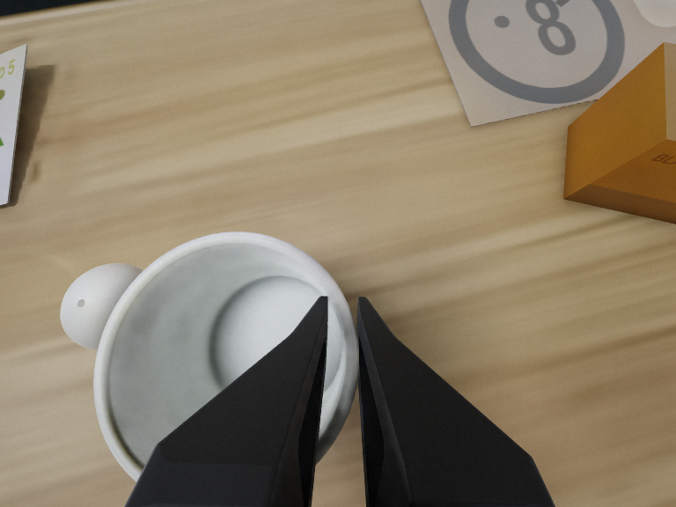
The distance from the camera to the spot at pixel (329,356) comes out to 185 mm.
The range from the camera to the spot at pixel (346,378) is 102 mm.
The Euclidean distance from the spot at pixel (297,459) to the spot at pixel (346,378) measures 45 mm.
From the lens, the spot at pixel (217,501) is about 38 mm away.
